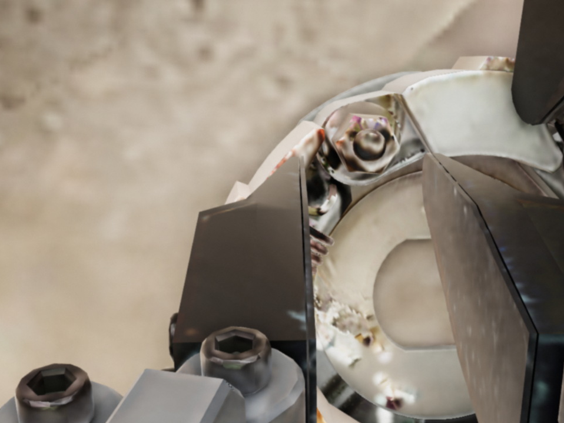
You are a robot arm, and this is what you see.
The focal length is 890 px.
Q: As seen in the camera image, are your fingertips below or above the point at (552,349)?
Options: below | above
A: above
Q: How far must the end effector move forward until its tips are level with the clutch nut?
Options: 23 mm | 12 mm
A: 23 mm
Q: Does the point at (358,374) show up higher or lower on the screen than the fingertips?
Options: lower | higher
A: lower
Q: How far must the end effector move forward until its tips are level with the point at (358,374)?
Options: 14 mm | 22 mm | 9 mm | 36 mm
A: 36 mm
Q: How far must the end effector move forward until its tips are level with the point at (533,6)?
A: 19 mm.
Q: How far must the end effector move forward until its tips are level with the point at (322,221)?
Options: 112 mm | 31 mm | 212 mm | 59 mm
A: 31 mm
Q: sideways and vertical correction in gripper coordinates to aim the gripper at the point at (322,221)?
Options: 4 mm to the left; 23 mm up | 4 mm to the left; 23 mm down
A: 4 mm to the left; 23 mm down
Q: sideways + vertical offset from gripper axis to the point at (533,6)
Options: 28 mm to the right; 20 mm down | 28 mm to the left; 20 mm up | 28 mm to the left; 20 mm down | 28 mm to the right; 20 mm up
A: 28 mm to the right; 20 mm up
